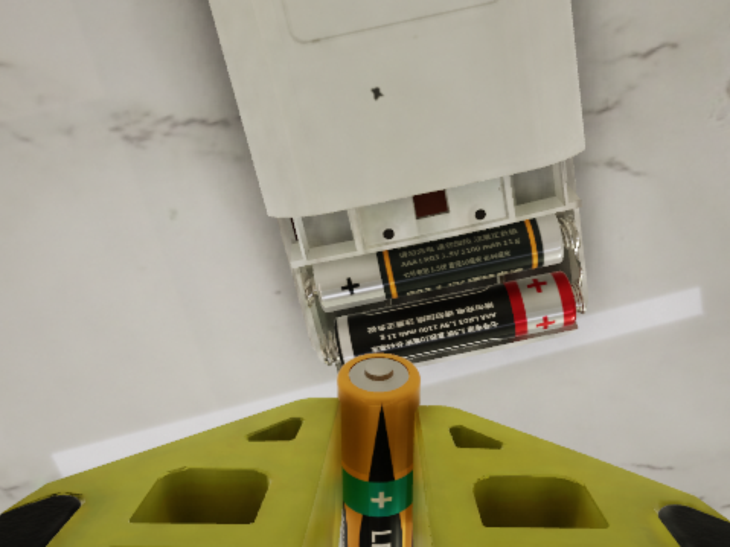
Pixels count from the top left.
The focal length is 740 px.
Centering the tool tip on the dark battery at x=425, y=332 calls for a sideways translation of 0.008m to the right.
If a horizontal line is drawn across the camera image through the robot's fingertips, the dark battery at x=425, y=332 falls above it.
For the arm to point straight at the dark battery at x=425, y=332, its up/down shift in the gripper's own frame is 0.011m down.
